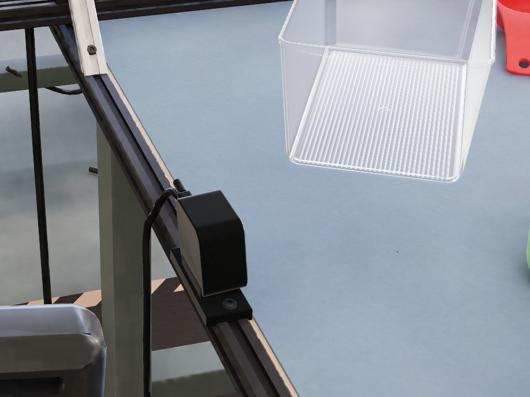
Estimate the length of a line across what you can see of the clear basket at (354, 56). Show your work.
Real size ≈ 13.6 cm
Edges: (278, 41), (490, 67)
Size in the image = sqrt((490 - 278)^2 + (67 - 41)^2) = 214 px
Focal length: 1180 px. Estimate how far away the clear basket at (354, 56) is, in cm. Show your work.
Distance from the camera = focal length * real size / size in the image = 1180 * 13.6 / 214 = 75.0 cm
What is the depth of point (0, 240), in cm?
230.3
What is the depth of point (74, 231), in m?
2.333
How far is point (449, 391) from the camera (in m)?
0.623
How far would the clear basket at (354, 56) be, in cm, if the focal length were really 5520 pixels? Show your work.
Distance from the camera = focal length * real size / size in the image = 5520 * 13.6 / 214 = 350.8 cm
